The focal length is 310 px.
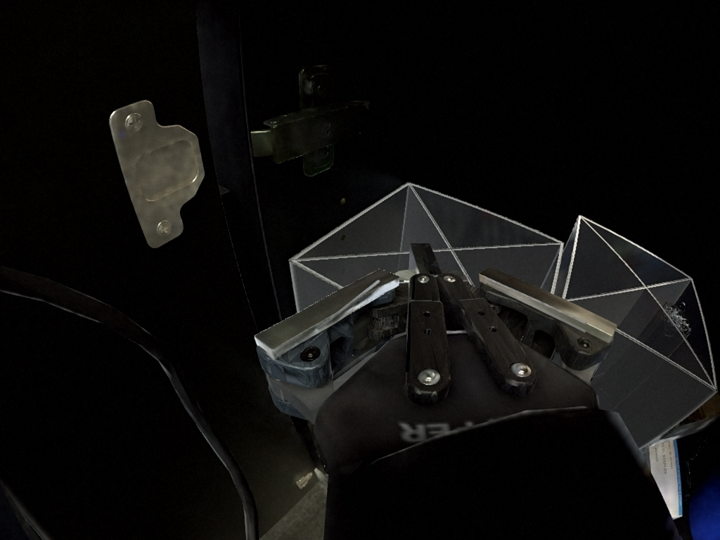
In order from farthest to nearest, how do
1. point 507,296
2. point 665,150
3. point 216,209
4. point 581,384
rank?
1. point 665,150
2. point 216,209
3. point 507,296
4. point 581,384

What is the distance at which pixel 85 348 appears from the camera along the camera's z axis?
0.097 meters

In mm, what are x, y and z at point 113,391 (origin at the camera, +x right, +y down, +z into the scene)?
(-124, 61, 115)

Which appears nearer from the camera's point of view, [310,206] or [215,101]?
[215,101]

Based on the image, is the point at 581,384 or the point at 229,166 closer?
the point at 581,384

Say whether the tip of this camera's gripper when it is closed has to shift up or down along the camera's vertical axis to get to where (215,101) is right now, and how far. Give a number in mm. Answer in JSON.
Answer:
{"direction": "up", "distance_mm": 78}

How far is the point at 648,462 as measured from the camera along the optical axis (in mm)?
175

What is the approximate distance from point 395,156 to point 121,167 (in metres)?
0.205

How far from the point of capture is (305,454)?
0.378 metres

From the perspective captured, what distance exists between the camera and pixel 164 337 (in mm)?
134

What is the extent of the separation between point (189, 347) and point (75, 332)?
0.220 feet

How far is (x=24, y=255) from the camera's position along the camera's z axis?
0.064 m

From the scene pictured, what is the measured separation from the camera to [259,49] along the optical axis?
0.110 m

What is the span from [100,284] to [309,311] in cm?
8.9

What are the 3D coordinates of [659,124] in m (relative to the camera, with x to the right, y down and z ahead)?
(0.521, -0.253, 0.320)

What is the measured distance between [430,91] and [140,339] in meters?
0.280

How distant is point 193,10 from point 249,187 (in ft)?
0.297

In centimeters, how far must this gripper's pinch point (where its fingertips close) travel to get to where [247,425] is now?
19.6

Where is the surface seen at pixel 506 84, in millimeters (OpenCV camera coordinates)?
(256, -323, 438)

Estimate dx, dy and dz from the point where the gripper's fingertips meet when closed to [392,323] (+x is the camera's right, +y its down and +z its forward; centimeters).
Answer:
(-1.9, 2.8, -4.5)

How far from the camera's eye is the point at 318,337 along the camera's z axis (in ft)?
0.308

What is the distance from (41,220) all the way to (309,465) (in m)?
0.475

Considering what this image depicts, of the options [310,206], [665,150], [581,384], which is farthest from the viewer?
[665,150]

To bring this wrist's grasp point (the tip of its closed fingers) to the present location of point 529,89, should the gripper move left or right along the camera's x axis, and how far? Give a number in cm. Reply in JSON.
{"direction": "right", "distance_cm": 28.3}

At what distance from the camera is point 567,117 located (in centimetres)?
43.7

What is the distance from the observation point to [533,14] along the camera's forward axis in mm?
164
